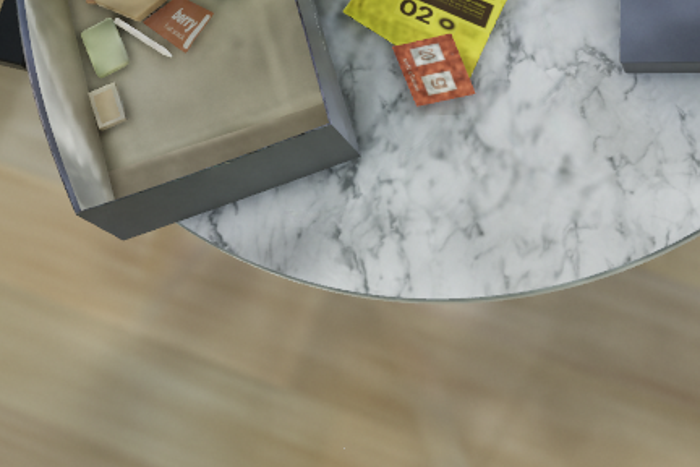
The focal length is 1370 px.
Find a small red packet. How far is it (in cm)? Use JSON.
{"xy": [435, 57], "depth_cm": 142.7}
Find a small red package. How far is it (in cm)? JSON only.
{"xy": [183, 25], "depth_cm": 147.9}
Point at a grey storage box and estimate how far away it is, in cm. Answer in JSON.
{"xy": [203, 153], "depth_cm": 145.0}
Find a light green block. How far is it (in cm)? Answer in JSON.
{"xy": [102, 44], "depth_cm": 148.5}
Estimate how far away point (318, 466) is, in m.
2.10
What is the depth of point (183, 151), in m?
1.45
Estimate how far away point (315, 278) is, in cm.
140.5
